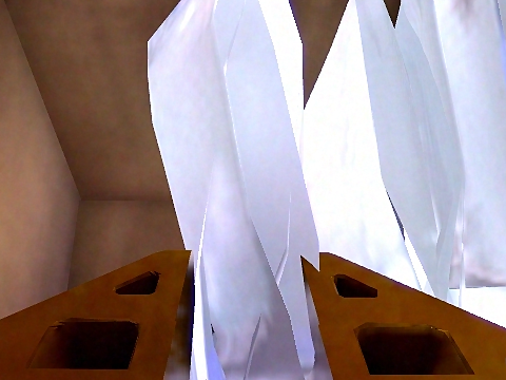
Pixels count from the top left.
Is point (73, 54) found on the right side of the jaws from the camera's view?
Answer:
No.
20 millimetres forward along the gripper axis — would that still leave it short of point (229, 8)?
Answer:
Yes.
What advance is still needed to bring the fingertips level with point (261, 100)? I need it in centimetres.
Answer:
2.4 centimetres in the pointing direction.
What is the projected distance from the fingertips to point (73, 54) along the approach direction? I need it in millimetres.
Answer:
60 millimetres more.
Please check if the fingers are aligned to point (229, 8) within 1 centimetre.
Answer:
No.
